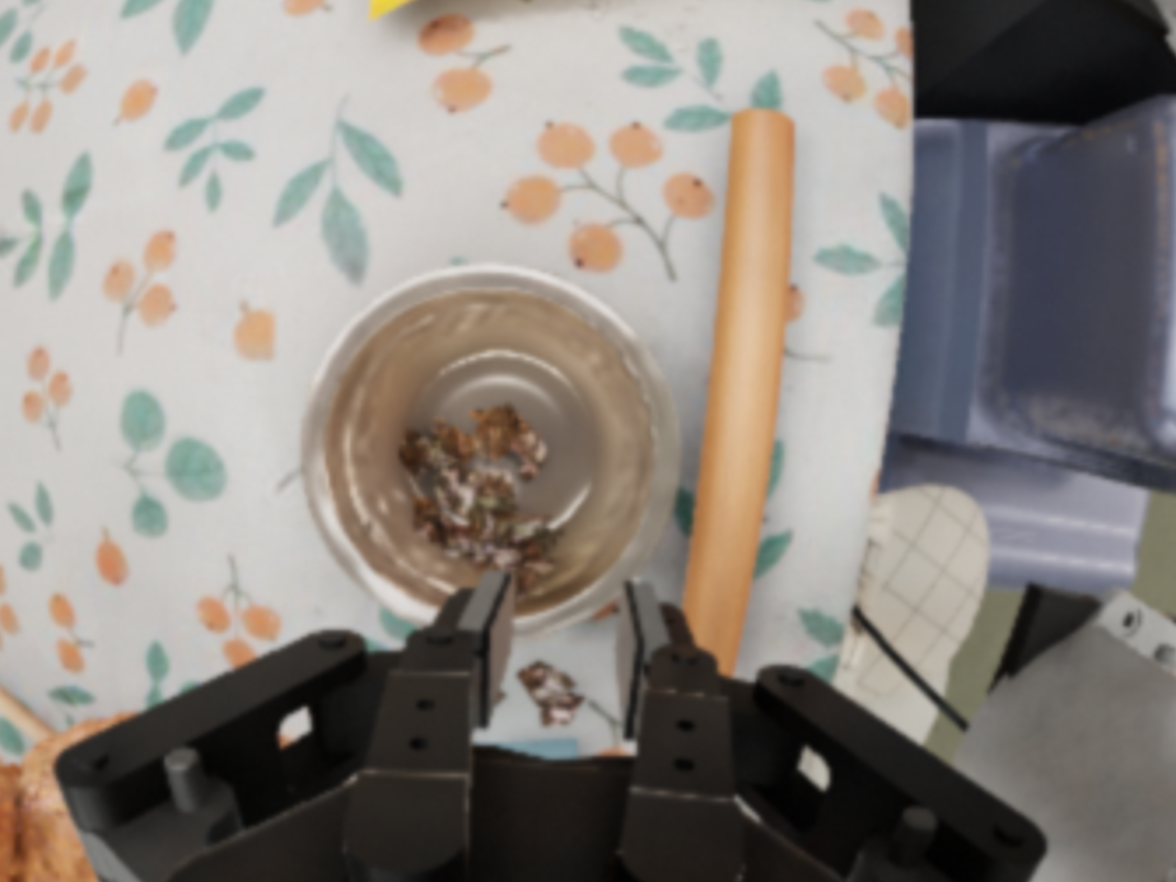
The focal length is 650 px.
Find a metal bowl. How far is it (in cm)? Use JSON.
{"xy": [432, 362], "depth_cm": 24.6}
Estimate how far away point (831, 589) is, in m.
0.272
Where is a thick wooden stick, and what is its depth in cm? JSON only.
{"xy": [747, 288], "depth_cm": 21.9}
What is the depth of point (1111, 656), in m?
0.235
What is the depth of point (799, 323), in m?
0.244
